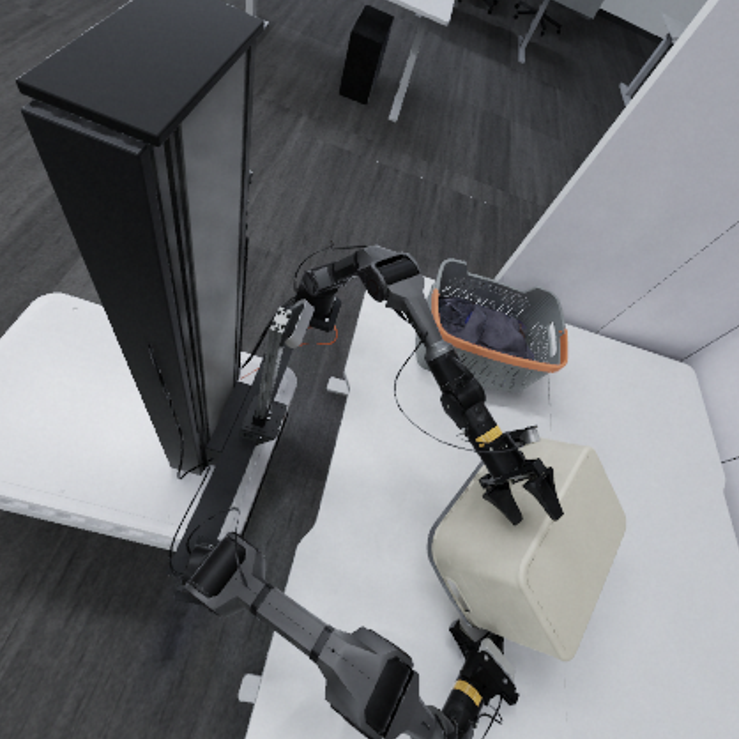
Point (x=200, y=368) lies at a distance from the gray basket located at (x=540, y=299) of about 93.3 cm.
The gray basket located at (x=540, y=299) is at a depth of 120.7 cm.
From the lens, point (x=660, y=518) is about 117.1 cm away.
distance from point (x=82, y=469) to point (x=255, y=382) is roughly 40.4 cm
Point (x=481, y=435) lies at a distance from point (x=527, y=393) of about 57.7 cm.
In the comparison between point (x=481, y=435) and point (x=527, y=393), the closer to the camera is point (x=481, y=435).
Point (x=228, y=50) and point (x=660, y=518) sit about 139.1 cm from each other.
